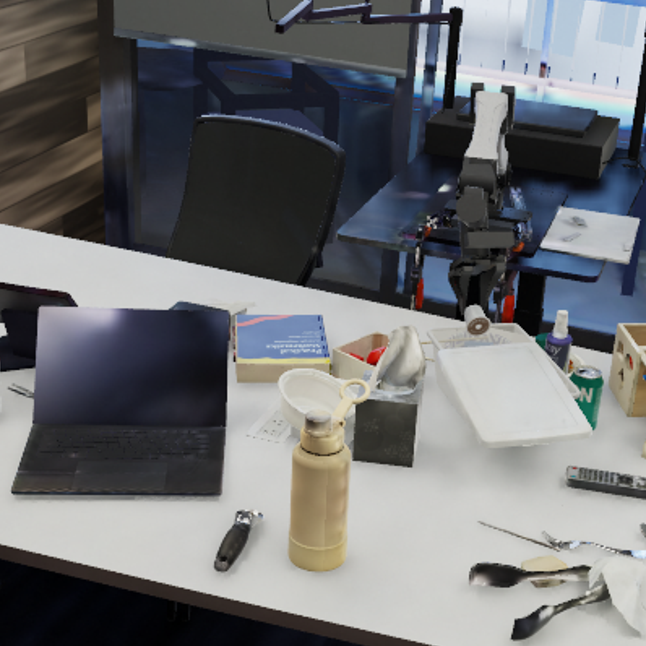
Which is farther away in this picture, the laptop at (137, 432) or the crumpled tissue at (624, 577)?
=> the laptop
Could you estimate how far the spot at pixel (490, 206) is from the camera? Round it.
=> 3.0 m
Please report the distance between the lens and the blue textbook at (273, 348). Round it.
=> 2.7 m
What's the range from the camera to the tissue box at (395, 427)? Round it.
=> 2.3 m
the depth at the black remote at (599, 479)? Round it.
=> 2.3 m
